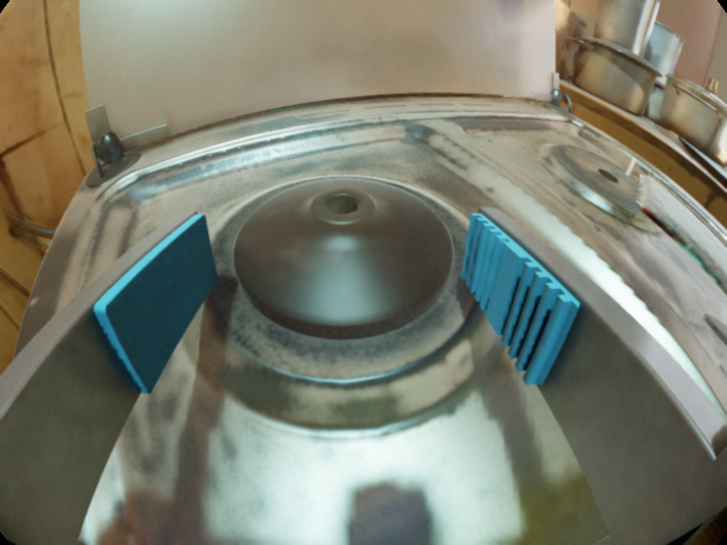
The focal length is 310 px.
Query: From where this photo was taken, how far away is the steel pot at (x=670, y=117) in cm? A rough figure will do. Don't use digits.
Result: Twenty-nine centimetres.
Query: Which would the camera see as farther away: pixel (x=198, y=234) or pixel (x=405, y=225)?
Result: Pixel (x=405, y=225).
Query: Depth of the dark burner cap at (x=325, y=249) from the viewer in cm? A rough figure will do. Don't use digits.
Result: Nine centimetres.
